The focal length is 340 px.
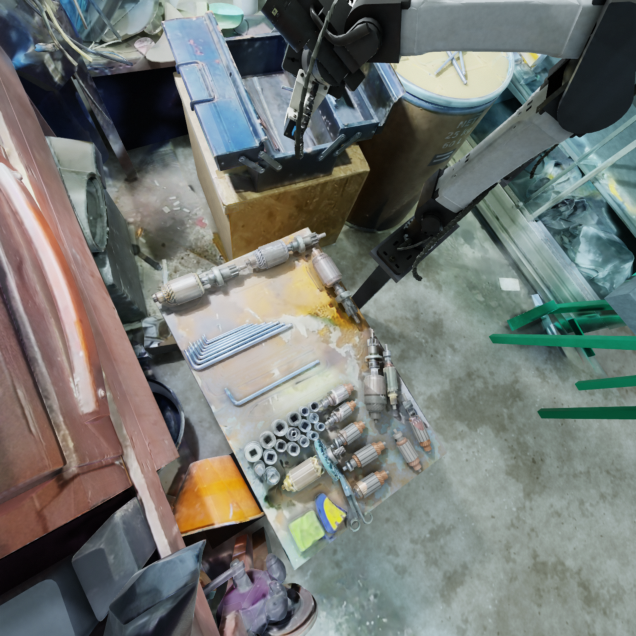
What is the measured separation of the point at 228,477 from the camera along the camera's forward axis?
88.9 cm

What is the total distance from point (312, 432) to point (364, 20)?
2.084 feet

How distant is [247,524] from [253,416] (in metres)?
0.472

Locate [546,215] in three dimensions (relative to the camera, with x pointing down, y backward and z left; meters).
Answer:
(-0.379, -1.263, -0.847)

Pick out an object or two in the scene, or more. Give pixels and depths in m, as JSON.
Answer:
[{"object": "orange bucket", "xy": [220, 501], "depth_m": 0.833}, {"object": "starter armature", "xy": [268, 254], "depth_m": 0.753}, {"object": "crumpled plastic sack", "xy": [591, 243], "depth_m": 1.221}, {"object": "gray geared metal shaft", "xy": [176, 287], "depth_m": 0.694}, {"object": "small armature", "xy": [341, 395], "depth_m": 0.716}]

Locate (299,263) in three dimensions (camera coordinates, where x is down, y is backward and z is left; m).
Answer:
(-0.131, -0.818, 0.044)

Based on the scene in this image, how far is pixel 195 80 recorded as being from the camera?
2.336 ft

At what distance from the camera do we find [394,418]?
758mm

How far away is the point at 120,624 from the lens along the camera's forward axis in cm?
37.5

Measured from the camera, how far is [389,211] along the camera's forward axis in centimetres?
123.3

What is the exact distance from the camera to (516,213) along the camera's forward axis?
1317 mm

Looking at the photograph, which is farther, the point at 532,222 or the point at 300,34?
the point at 532,222

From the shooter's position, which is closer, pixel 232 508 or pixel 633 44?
pixel 633 44

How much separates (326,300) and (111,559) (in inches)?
22.89

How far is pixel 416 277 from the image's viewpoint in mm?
653

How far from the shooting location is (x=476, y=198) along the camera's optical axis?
550mm

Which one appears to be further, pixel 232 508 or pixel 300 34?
pixel 232 508

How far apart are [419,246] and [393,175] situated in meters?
0.459
